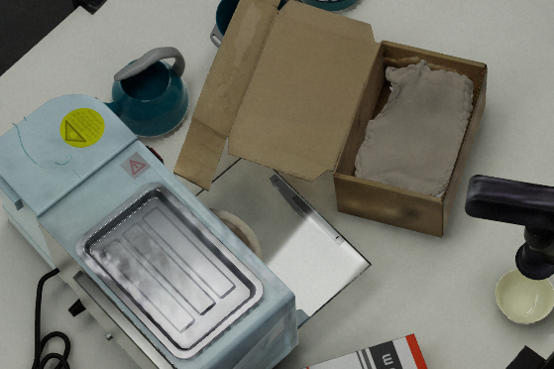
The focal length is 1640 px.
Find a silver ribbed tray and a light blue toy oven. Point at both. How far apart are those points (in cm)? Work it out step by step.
Silver ribbed tray: at (161, 234), depth ≈ 216.4 cm
Light blue toy oven: at (90, 149), depth ≈ 222.2 cm
Difference in the image plane ≈ 14.9 cm
Depth difference = 222.2 − 216.4 = 5.8 cm
Distance = √(difference in the image plane² + depth difference²) = √(14.9² + 5.8²) = 16.0 cm
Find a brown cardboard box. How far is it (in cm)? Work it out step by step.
Pixel: (326, 98)
Opposite edges: (217, 52), (473, 141)
Span in pixels = √((473 − 217)² + (141 − 52)²) = 271 px
True span ≈ 38.7 cm
Depth = focal length × true span ÷ span in pixels = 1640 × 38.7 ÷ 271 = 234.2 cm
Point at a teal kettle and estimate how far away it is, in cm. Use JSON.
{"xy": [147, 102], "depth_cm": 241.0}
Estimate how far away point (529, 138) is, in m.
2.422
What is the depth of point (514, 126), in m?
2.433
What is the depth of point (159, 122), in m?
2.433
